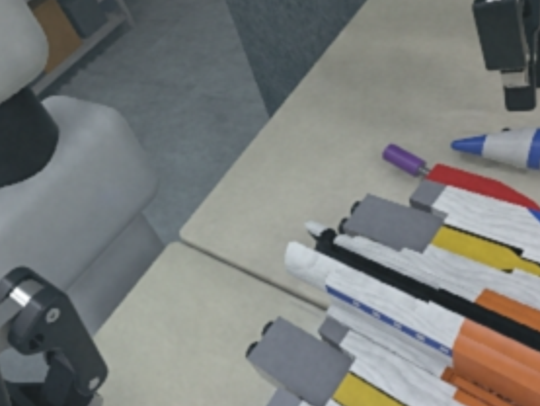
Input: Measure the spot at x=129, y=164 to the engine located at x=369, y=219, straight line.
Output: 365 millimetres
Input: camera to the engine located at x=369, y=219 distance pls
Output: 333 millimetres
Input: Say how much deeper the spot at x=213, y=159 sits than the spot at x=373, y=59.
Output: 1399 millimetres
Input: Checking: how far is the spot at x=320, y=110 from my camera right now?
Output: 582 millimetres
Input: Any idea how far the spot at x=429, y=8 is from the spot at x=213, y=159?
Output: 1437 millimetres
